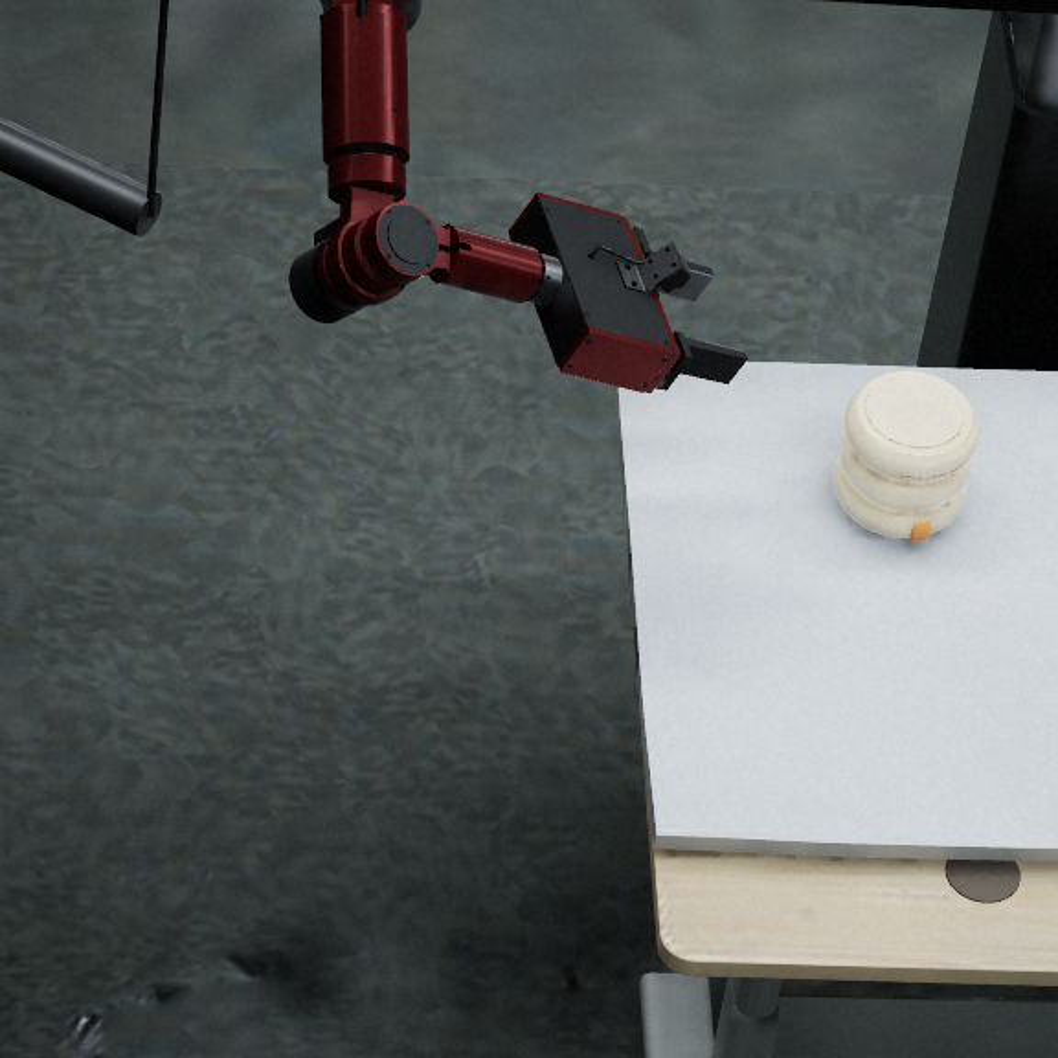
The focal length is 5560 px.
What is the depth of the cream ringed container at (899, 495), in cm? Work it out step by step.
True size ~ 12.9 cm
Edge pixels: (889, 536), (922, 373)
Apparent size = sqrt((922 - 889)**2 + (536 - 373)**2) = 166 px
Distance = focal length * true size / apparent size = 5560 * 12.9 / 166 = 432.1 cm
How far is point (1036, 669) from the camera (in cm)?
424.2
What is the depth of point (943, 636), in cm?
425.3
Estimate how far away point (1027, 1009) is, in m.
4.341
